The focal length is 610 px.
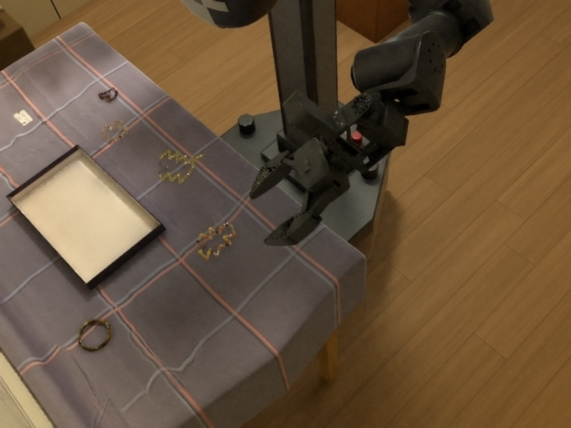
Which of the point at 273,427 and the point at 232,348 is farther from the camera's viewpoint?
the point at 273,427

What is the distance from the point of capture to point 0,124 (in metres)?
1.476

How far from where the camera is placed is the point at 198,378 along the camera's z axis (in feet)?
3.597

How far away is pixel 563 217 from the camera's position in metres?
2.071

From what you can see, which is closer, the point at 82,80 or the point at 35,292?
the point at 35,292

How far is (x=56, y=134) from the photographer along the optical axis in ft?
4.734

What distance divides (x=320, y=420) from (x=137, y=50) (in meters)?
1.768

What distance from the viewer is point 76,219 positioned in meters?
1.308

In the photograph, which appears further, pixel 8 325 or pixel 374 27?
pixel 374 27

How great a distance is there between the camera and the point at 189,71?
2.592 m

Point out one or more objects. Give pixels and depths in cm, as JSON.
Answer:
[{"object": "yellow bead necklace", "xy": [168, 174], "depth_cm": 134.6}, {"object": "pale pink bead strand", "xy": [125, 128], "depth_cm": 142.2}, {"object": "mixed colour bead necklace", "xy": [218, 218], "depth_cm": 127.3}, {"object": "shallow rectangular tray", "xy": [93, 240], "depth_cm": 127.6}, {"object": "brown mottled bangle", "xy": [97, 321], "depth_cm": 117.2}]

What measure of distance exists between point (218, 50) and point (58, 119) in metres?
1.293

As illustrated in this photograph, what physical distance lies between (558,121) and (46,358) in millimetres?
1956

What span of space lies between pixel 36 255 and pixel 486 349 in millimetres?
1306

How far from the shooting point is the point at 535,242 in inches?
79.92

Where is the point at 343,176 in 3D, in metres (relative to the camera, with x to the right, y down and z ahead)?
(0.084, -0.055, 0.897)

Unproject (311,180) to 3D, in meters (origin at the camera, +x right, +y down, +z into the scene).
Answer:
(0.037, -0.049, 0.882)

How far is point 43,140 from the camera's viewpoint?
1.438 meters
